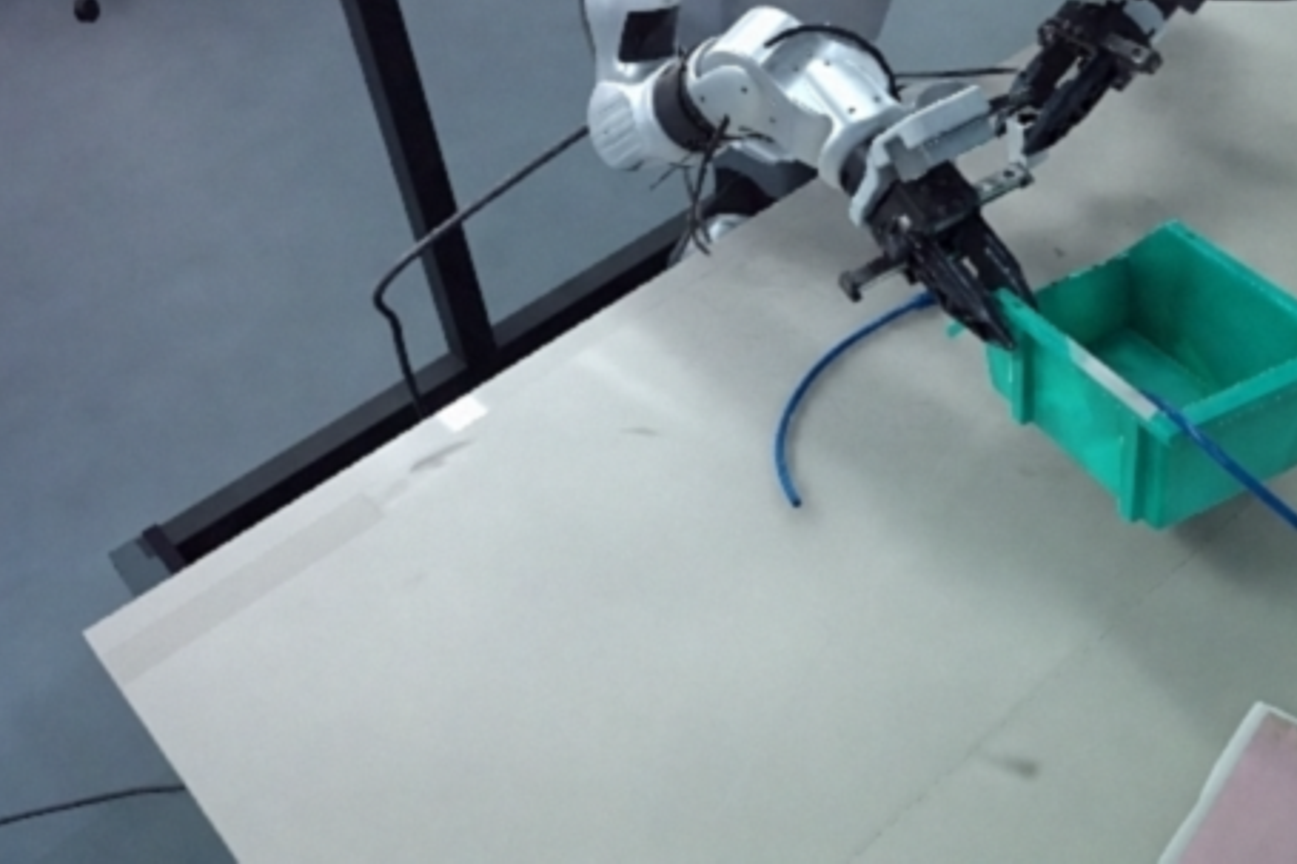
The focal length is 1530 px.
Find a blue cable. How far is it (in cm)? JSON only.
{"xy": [799, 392], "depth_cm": 91.6}
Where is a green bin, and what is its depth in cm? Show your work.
Location: (1187, 315)
Endpoints: (1087, 470), (1227, 254)
Apparent size = √((1227 − 1087)² + (470 − 254)²) = 257 px
True size ≈ 13.5 cm
Distance from the camera = focal length × true size / apparent size = 1530 × 13.5 / 257 = 80.4 cm
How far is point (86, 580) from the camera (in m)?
1.99
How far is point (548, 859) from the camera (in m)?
0.70
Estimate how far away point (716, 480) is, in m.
0.88
